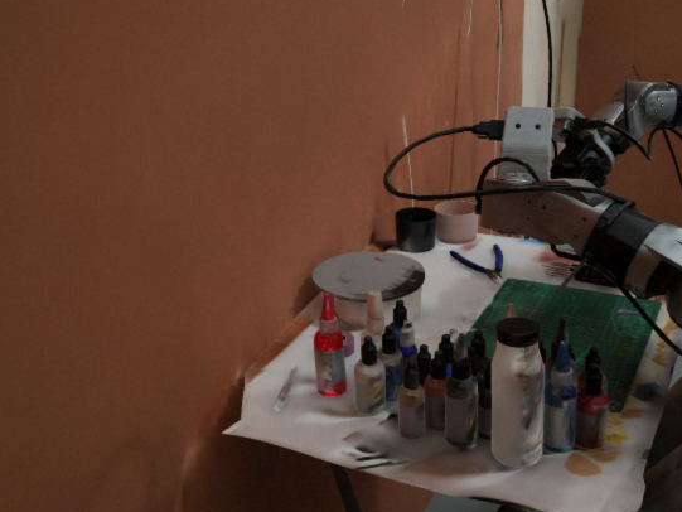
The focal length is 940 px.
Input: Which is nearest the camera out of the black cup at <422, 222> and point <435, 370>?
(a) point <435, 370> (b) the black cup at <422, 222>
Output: a
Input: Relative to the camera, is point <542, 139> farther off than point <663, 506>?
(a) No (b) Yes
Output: a
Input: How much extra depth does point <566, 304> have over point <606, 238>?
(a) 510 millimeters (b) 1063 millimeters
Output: a
